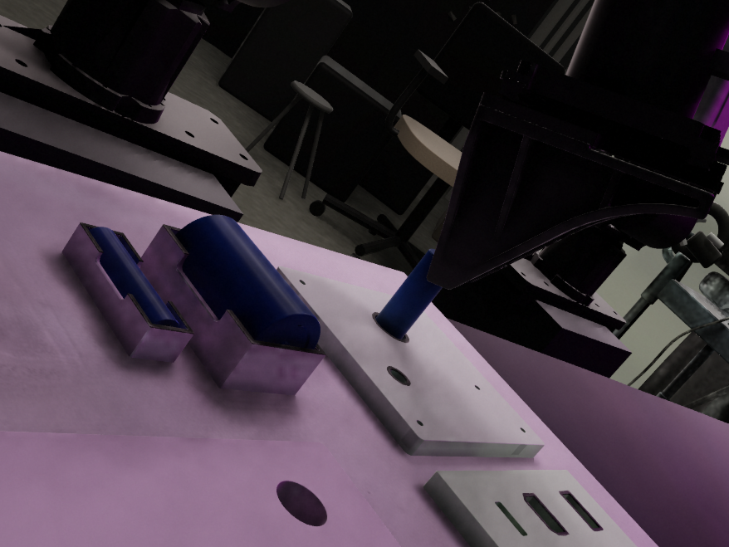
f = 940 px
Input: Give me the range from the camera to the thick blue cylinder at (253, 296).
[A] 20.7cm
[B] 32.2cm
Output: [B] 32.2cm
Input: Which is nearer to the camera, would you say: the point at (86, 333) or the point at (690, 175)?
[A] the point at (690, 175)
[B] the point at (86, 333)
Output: [B] the point at (86, 333)
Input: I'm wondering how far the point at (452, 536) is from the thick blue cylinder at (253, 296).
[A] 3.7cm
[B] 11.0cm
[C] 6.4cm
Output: [B] 11.0cm
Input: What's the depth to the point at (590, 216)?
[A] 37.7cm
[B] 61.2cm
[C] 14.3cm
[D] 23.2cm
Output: [A] 37.7cm
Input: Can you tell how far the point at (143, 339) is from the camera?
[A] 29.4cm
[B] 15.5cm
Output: [A] 29.4cm
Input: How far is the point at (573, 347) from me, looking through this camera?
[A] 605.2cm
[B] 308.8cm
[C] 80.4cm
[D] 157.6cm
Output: [C] 80.4cm
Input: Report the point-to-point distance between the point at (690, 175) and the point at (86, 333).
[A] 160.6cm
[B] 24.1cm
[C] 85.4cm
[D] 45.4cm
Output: [B] 24.1cm
